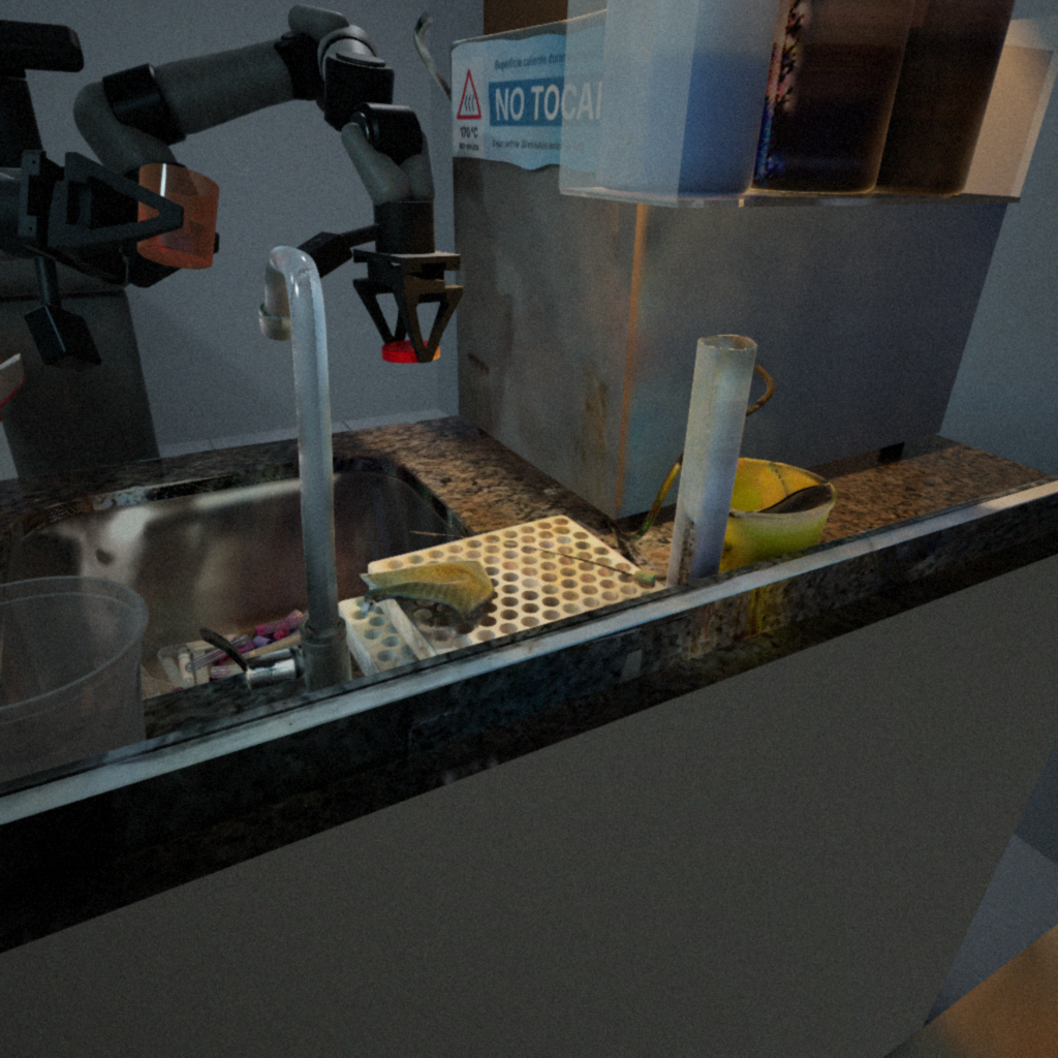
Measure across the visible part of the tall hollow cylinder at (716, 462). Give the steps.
Actual size ≈ 3.7 cm
Edges: (683, 458), (737, 465)
Apparent size = √((737 - 683)² + (465 - 458)²) = 54 px
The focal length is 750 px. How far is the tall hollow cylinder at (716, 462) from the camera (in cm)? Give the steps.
Depth = focal length × actual size / apparent size = 750 × 3.7 / 54 = 51.4 cm
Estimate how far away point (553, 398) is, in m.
0.762
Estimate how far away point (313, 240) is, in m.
0.676
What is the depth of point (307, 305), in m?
0.384
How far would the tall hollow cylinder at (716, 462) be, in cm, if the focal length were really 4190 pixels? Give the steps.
Depth = focal length × actual size / apparent size = 4190 × 3.7 / 54 = 287.1 cm
